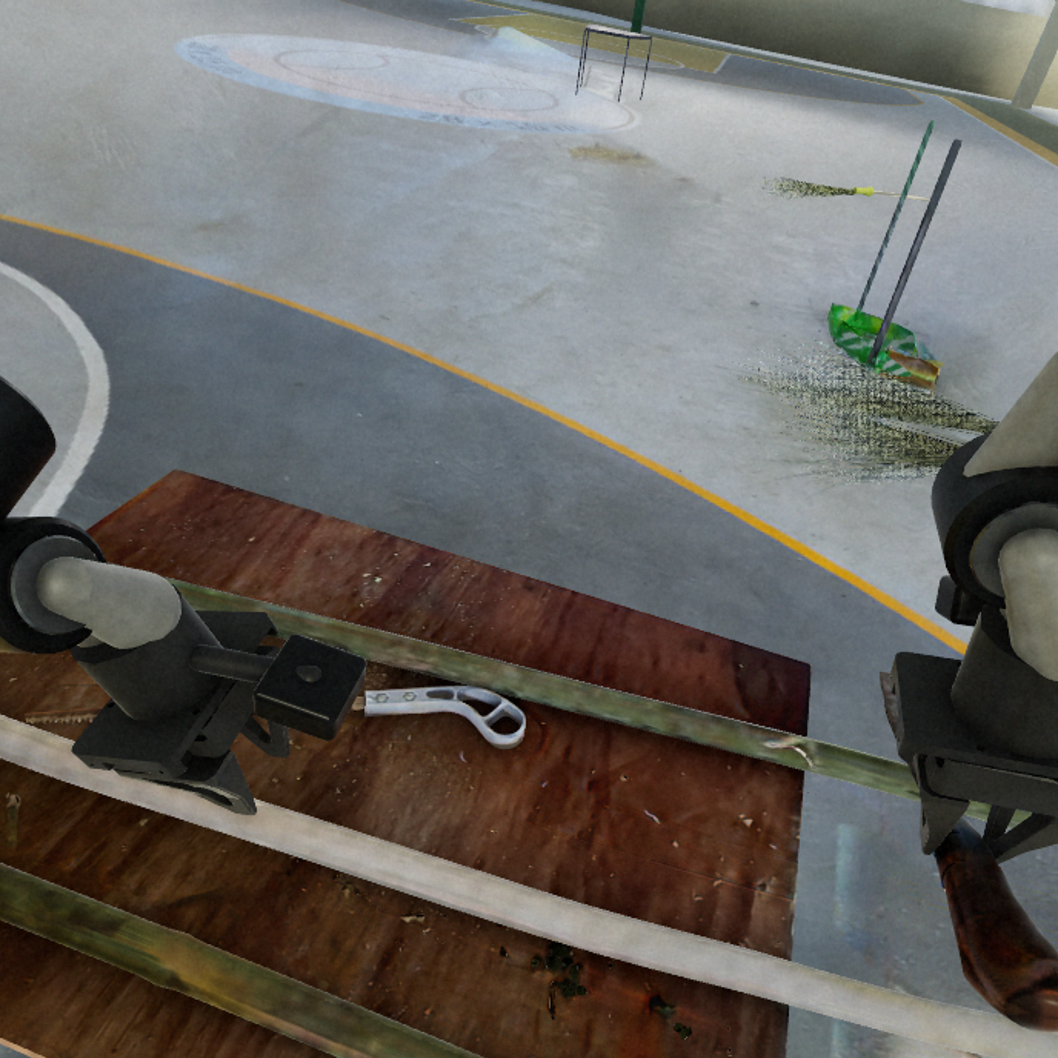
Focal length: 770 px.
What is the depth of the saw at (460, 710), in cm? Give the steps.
True size ≈ 12.3 cm
Opposite edges: (376, 690), (525, 726)
Size in the image = √((525 - 376)² + (726 - 690)²) = 153 px
Distance from the camera = focal length × true size / size in the image = 770 × 12.3 / 153 = 61.9 cm
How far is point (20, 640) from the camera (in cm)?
31.0
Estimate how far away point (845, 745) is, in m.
1.613
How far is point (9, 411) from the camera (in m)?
0.298
